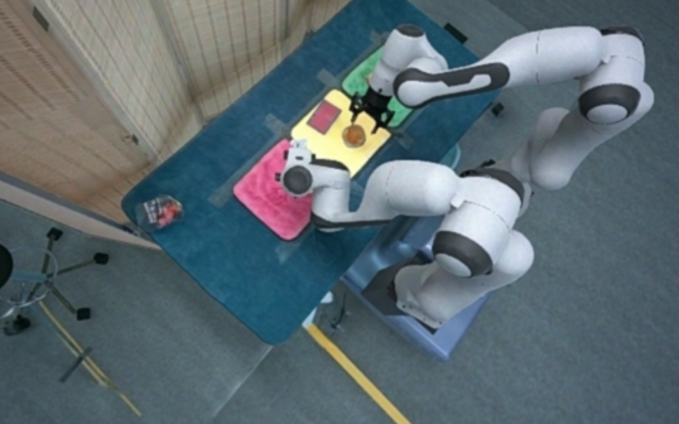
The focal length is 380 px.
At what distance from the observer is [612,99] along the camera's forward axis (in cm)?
77.7

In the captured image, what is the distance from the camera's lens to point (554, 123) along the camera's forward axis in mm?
1115

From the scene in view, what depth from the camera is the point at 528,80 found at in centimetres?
84.3

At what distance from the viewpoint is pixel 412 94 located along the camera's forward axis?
907 millimetres

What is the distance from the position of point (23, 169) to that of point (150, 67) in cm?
53.1

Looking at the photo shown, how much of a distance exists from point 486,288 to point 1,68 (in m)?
1.15

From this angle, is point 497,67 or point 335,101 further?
point 335,101

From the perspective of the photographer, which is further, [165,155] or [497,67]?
[165,155]

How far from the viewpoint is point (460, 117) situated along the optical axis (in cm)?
152.1

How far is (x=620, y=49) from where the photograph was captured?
31.39 inches

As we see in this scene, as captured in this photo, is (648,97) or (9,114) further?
(9,114)

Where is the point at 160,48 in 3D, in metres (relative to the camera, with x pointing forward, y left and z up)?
(1.363, 0.668, 0.610)

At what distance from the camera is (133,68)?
1123 millimetres

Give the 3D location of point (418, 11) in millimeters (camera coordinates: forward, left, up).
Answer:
(1628, -336, 861)

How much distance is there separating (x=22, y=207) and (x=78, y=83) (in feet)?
2.47

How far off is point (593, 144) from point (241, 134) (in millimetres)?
1075

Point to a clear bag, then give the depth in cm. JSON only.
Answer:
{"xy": [163, 212], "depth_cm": 118.3}

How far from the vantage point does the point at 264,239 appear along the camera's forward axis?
1281 mm
